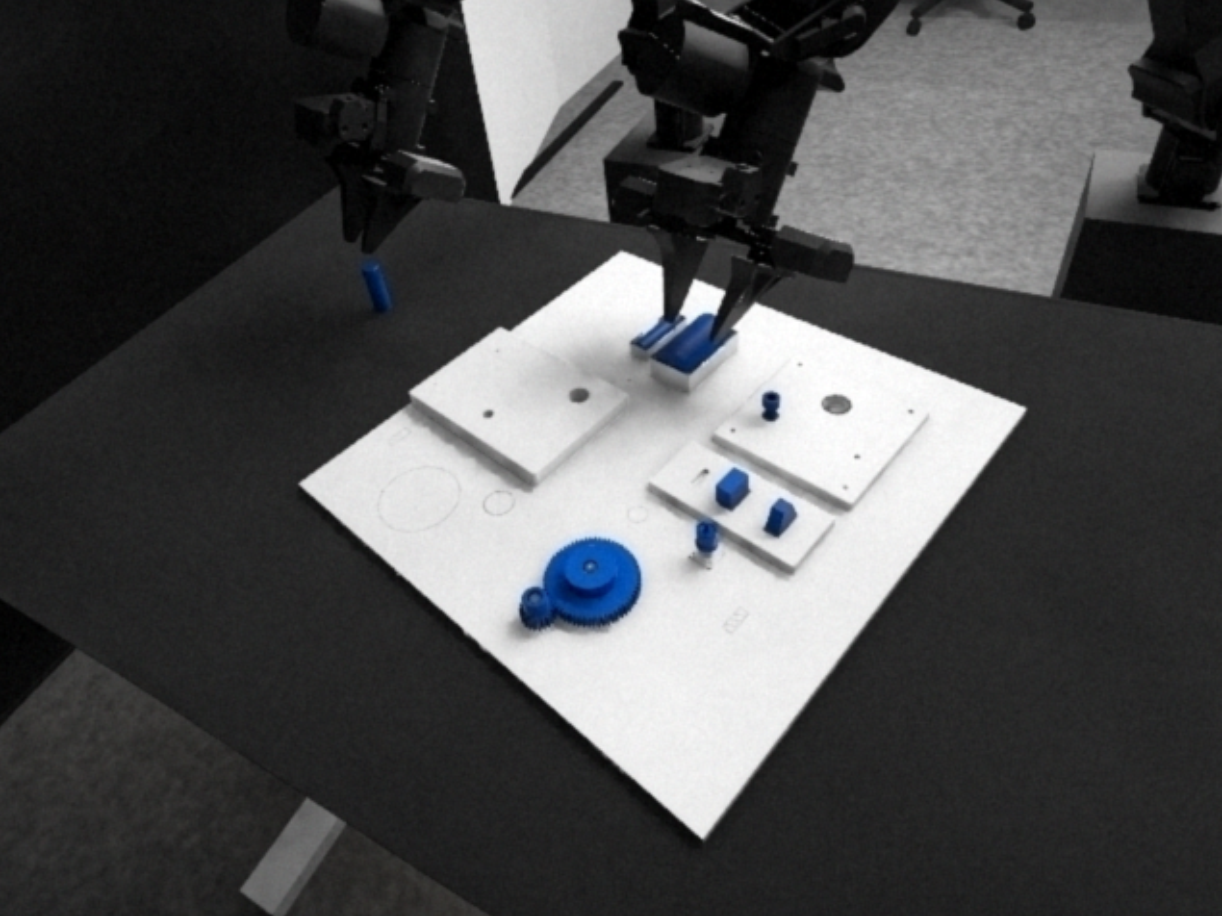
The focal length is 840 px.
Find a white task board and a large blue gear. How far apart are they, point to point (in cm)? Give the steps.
White task board: at (724, 657), depth ≈ 48.9 cm
Large blue gear: at (570, 599), depth ≈ 52.2 cm
Gap in the image plane ≈ 9.2 cm
Depth gap = 52.2 − 48.9 = 3.3 cm
Distance = √(gap in the image plane² + depth gap²) = √(9.2² + 3.3²) = 9.8 cm
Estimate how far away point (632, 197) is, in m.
0.660
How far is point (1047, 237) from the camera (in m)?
2.024
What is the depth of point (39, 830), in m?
1.267
